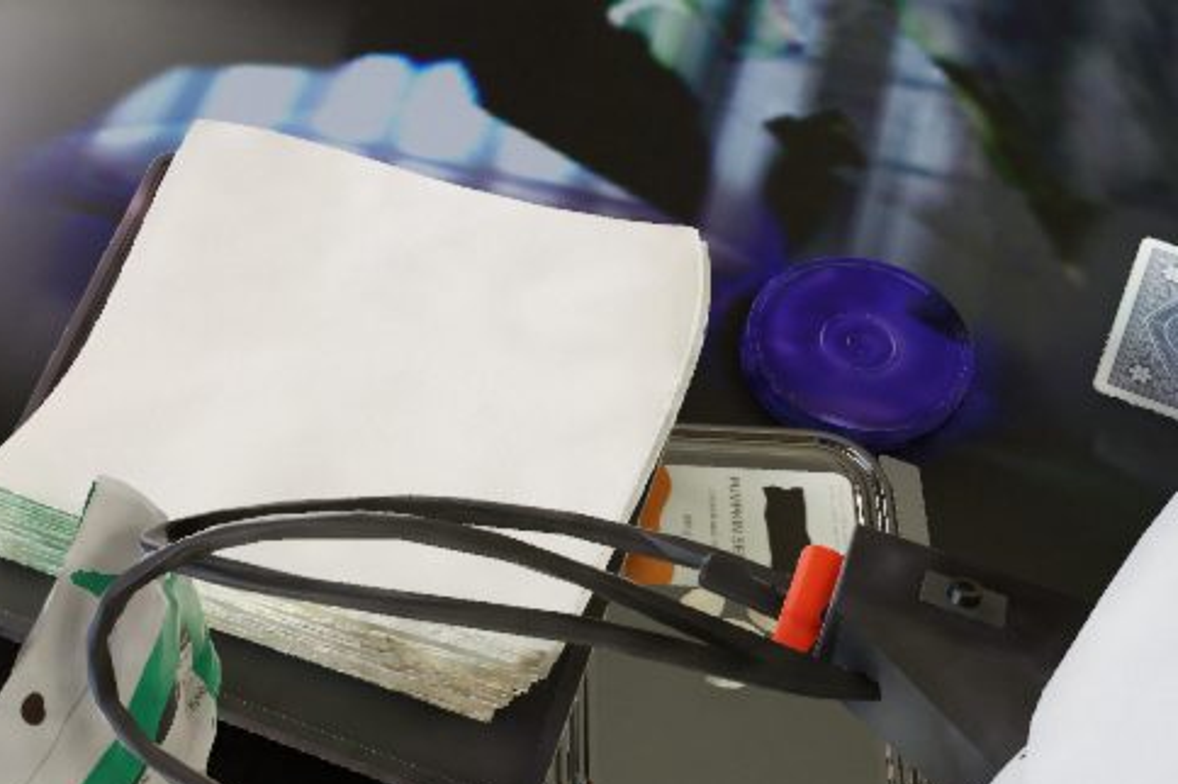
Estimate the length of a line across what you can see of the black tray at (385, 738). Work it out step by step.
Actual size ≈ 10.4 cm
Edge pixels: (226, 722), (561, 736)
Size in pixels = √((561 - 226)² + (736 - 722)²) = 335 px
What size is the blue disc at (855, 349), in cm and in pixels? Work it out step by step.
Actual size ≈ 8.5 cm
Edge pixels: (747, 318), (968, 382)
Size in pixels = √((968 - 747)² + (382 - 318)²) = 230 px
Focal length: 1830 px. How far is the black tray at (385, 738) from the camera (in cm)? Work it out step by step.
Depth = focal length · actual size / size in pixels = 1830 · 10.4 / 335 = 56.8 cm
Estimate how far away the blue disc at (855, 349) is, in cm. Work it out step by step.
Depth = focal length · actual size / size in pixels = 1830 · 8.5 / 230 = 67.6 cm
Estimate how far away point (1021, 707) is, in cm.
35.7
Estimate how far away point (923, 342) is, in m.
0.70
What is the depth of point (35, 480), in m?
0.55
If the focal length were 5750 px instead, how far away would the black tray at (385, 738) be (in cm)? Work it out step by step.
Depth = focal length · actual size / size in pixels = 5750 · 10.4 / 335 = 178.5 cm
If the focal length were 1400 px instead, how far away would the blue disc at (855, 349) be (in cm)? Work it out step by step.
Depth = focal length · actual size / size in pixels = 1400 · 8.5 / 230 = 51.7 cm
